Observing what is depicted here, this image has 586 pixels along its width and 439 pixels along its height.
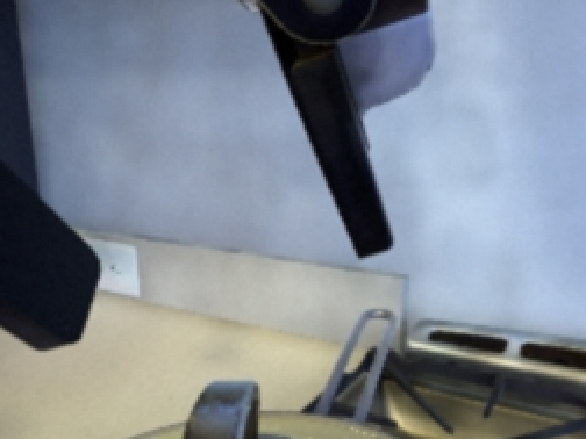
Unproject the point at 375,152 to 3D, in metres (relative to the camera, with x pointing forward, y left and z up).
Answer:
(0.598, -0.109, 0.080)

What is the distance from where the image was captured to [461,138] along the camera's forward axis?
21.08 inches

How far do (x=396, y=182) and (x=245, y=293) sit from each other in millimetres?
272

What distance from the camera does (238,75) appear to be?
697mm

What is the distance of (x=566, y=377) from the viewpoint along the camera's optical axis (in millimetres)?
428

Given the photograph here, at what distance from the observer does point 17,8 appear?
920 mm

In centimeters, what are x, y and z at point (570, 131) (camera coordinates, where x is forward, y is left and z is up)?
(46.9, -29.1, 9.1)

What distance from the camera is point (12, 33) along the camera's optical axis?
0.907m

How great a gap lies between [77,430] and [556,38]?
1.937ft

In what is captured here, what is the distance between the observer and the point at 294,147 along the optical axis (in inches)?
26.11

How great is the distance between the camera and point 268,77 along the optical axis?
0.670 meters

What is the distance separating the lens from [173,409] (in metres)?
0.511

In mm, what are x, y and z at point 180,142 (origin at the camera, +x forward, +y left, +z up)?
(772, 144, 106)

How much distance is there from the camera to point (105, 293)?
2.914ft
